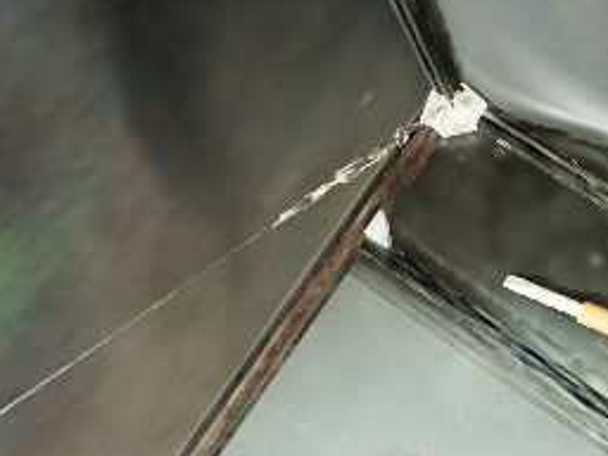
**Camera distance of point column 552, row 141, in mm? Use a full sentence.**
In this image, the depth of point column 552, row 141 is roughly 1046 mm.

**What is the Euclidean distance between point column 552, row 141 and point column 117, row 243, in mm? Use a full sentence.**
The distance separating point column 552, row 141 and point column 117, row 243 is roughly 569 mm.

**I'd like the distance from the camera to point column 176, row 84. (Unit: mm) Use a full sentence.**
The estimated depth of point column 176, row 84 from the camera is 579 mm.

**What distance is point column 483, row 184 from the camera at, in mm? Use a full sentence.**
Judging by eye, point column 483, row 184 is 991 mm from the camera.

